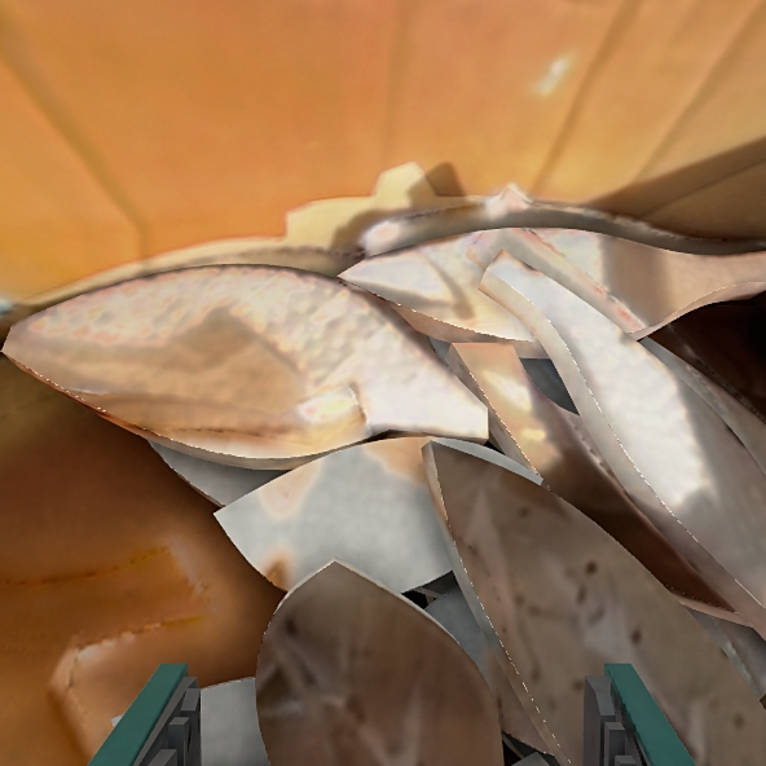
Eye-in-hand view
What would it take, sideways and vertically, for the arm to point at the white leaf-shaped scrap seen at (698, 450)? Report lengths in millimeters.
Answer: right 66 / up 30
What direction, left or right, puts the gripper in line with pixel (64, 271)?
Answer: left
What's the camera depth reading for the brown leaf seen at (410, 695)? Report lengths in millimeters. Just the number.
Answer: 111
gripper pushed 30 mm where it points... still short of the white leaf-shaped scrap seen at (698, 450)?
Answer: yes
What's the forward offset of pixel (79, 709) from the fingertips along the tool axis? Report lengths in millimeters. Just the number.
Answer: 40
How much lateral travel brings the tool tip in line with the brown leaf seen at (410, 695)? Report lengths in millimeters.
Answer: right 2
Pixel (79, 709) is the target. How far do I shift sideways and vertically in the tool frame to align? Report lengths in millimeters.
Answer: left 70 / down 25
